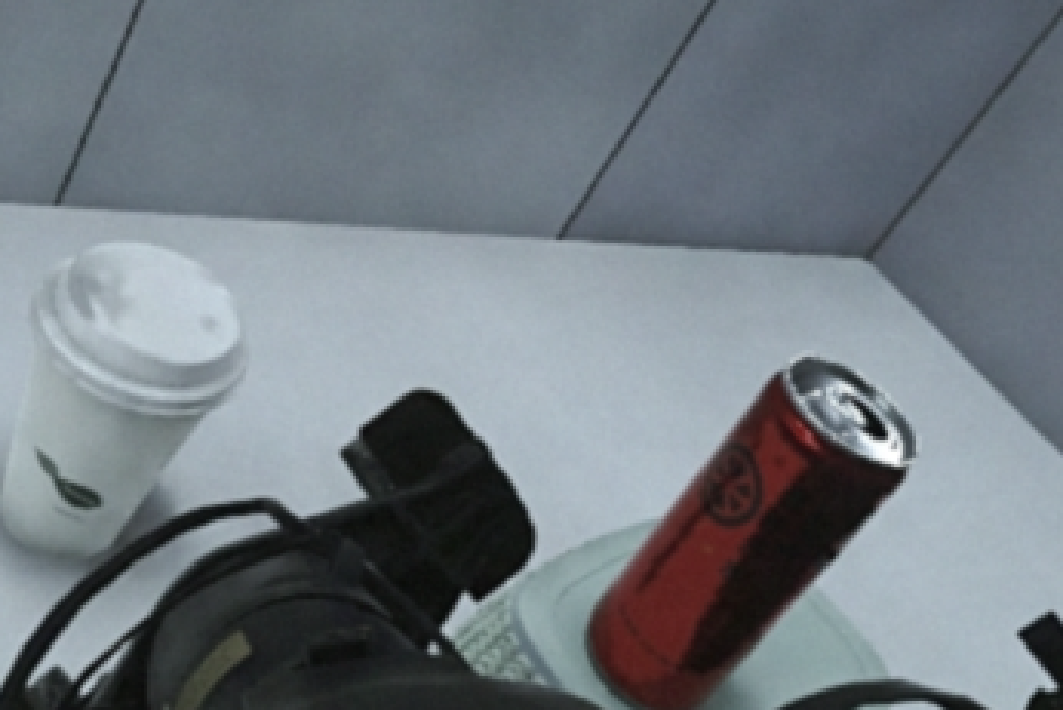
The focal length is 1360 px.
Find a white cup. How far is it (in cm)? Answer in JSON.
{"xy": [112, 376], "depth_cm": 52.5}
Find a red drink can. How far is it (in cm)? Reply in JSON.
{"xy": [683, 622], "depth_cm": 50.4}
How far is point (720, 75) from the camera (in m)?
1.006
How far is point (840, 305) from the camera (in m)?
1.185
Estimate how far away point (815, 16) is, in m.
1.013
